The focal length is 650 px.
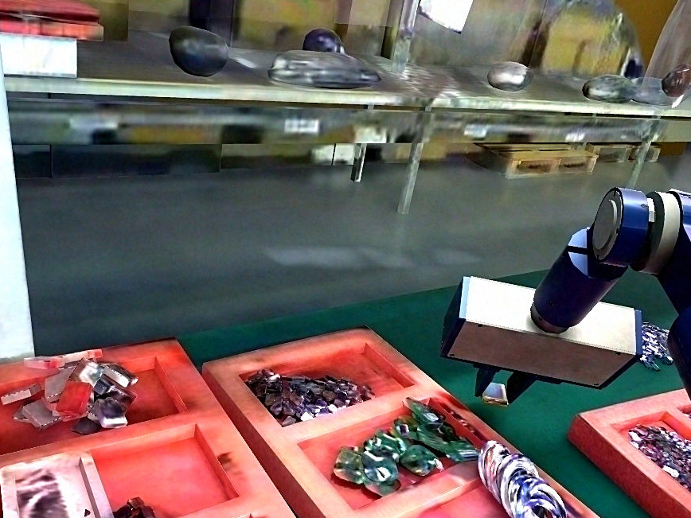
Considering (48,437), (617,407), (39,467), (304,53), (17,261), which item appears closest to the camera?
(39,467)

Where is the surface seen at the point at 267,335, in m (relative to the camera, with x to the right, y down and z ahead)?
(-0.096, 0.094, 0.795)

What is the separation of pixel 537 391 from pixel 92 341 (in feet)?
4.90

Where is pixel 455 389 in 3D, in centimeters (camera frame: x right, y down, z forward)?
(12.9, 15.3, 75.8)

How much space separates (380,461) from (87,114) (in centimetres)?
194.8

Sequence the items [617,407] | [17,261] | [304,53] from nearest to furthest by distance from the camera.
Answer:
1. [17,261]
2. [617,407]
3. [304,53]

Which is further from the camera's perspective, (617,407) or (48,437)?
(617,407)

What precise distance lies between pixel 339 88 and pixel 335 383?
1.86 meters

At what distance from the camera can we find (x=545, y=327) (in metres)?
0.53

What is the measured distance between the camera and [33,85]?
174.6cm

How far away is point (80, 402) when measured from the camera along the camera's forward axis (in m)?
0.54

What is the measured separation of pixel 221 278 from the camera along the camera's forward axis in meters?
2.40

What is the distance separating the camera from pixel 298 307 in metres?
2.30

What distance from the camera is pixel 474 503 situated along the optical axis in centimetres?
56.9

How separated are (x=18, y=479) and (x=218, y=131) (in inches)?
82.70

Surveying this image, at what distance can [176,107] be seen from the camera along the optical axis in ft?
7.68

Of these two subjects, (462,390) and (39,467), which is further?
(462,390)

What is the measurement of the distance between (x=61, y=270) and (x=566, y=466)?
200.8cm

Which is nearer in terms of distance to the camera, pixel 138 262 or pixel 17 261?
pixel 17 261

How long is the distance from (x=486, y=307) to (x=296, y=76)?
187.6cm

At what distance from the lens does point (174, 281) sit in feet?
7.62

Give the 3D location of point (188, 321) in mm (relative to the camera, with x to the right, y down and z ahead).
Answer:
(-510, 202, 2099)

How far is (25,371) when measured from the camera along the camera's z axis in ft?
1.98
